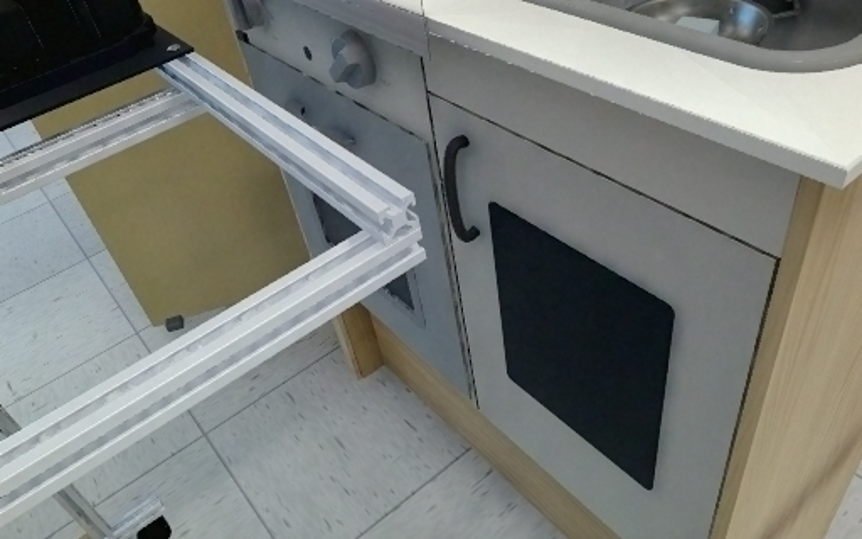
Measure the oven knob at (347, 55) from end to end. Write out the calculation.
True span ≈ 4.3 cm
Opposite edges: (340, 34), (359, 89)
Span in pixels = √((359 - 340)² + (89 - 34)²) = 58 px
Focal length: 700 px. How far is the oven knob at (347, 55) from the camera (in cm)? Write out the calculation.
Distance from the camera = focal length · true span / span in pixels = 700 · 4.3 / 58 = 51.9 cm
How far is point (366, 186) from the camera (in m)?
0.33
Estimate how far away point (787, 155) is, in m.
0.28
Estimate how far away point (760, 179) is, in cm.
30.8
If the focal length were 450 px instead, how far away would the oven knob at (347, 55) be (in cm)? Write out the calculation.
Distance from the camera = focal length · true span / span in pixels = 450 · 4.3 / 58 = 33.4 cm
